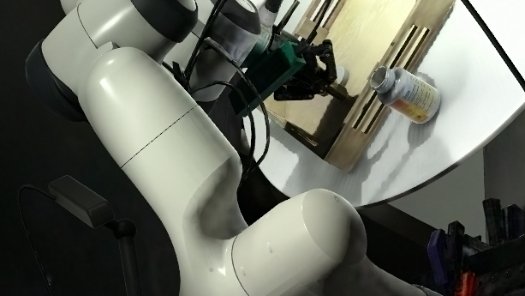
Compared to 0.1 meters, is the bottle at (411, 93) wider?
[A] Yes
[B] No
B
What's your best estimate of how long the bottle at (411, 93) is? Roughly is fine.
0.1 meters.
